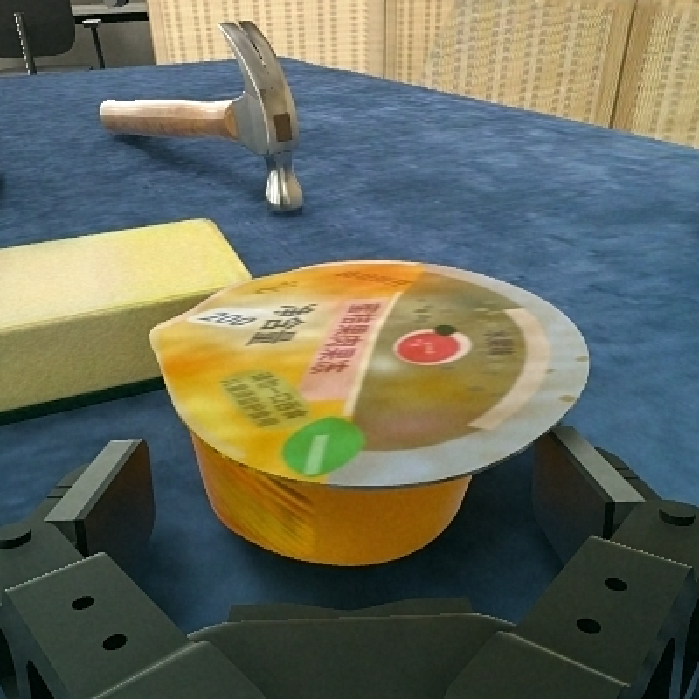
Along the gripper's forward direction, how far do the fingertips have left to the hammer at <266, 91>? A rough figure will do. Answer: 0.21m
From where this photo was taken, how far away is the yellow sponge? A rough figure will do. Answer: 0.19m
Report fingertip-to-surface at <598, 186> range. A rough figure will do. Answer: 0.31m
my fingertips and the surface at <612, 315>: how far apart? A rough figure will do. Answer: 0.14m
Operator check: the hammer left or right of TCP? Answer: left
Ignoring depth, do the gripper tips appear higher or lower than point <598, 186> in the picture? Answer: lower
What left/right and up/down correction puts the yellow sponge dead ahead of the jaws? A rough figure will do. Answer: 0.08m left, 0.02m up
